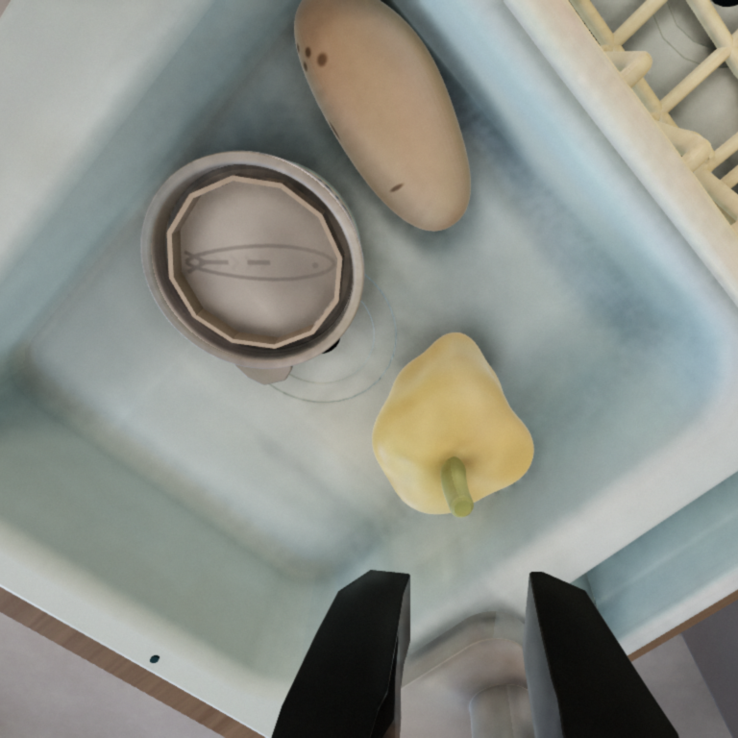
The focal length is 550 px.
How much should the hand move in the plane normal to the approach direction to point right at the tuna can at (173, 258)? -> Move the gripper 8.4 centimetres to the left and 6.0 centimetres up.
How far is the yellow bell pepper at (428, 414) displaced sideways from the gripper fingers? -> Roughly 0.8 centimetres to the left.
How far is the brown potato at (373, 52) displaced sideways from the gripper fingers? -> Roughly 2.2 centimetres to the left.
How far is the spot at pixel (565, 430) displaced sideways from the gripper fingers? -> Roughly 4.3 centimetres to the right.
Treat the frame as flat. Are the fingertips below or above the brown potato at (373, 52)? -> The fingertips appear below the brown potato at (373, 52) in the frame.
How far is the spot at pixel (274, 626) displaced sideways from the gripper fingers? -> Roughly 7.3 centimetres to the left.
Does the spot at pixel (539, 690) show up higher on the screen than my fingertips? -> No.
